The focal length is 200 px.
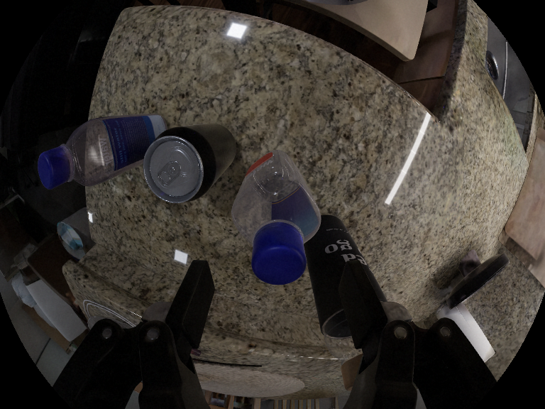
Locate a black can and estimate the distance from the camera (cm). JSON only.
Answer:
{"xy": [201, 155], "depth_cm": 13.8}

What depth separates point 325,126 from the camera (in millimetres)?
238

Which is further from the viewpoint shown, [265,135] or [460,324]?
[460,324]

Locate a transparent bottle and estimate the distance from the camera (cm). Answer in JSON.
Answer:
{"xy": [106, 139], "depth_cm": 12.0}

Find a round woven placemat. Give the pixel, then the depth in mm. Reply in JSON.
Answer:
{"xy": [245, 384], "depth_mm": 365}

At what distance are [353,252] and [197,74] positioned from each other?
29.2 centimetres

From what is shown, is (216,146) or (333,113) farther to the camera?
(333,113)

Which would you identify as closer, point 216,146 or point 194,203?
point 216,146

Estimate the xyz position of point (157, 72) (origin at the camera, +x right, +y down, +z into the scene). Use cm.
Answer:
(-16.2, -18.4, 20.0)

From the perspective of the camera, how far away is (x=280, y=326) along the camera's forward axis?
353 mm

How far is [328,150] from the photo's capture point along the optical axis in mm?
252

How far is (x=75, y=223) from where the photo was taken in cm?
106.2

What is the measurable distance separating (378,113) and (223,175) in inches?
9.28

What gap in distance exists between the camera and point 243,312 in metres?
0.36

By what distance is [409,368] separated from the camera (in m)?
0.03

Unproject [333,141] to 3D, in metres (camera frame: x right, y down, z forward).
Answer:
(0.082, -0.084, 0.246)

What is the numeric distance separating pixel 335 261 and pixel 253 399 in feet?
3.04

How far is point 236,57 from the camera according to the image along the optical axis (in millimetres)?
200

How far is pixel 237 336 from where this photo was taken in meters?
0.30

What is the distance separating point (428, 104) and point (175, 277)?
641 millimetres
